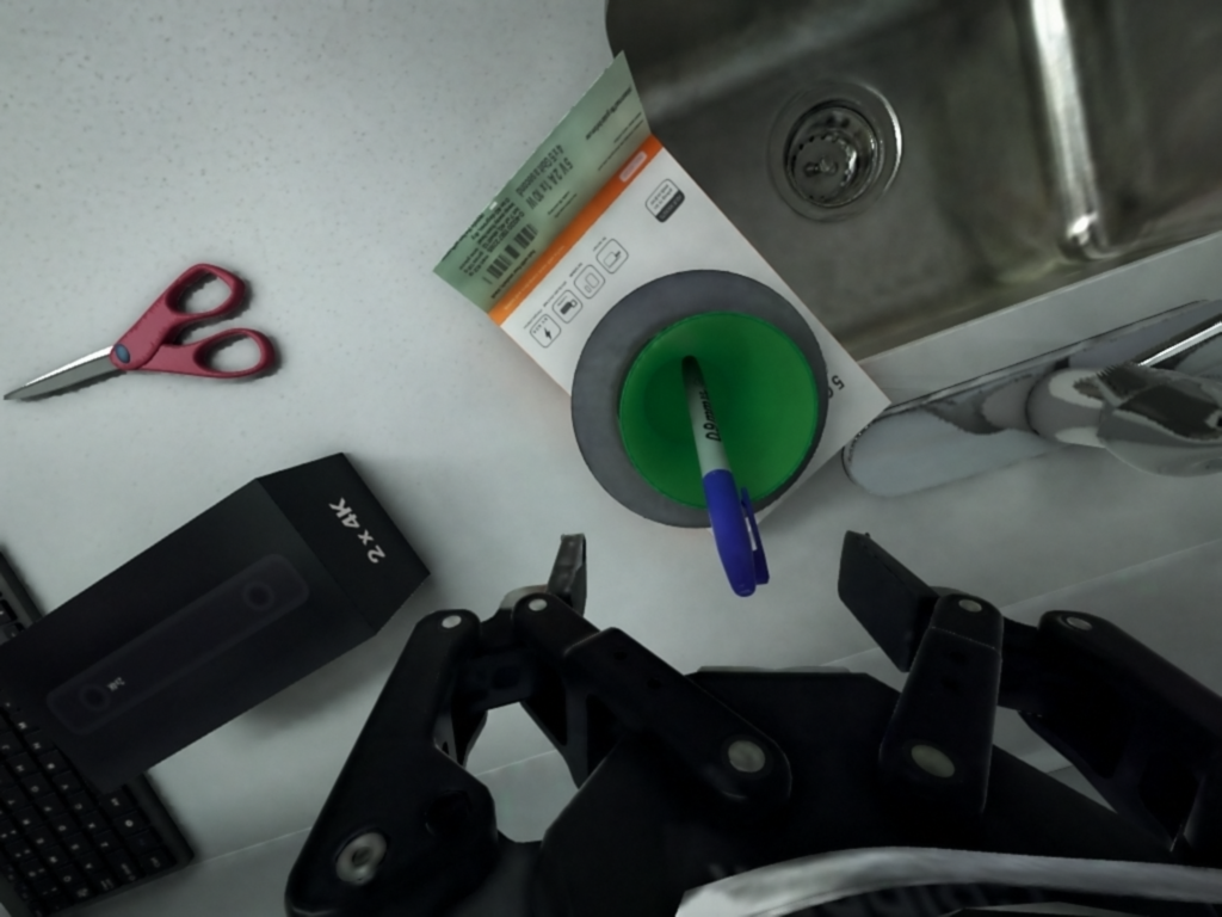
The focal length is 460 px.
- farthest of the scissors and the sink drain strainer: The sink drain strainer.
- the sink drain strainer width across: 79 millimetres.
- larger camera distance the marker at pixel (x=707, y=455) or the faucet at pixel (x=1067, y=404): The faucet.
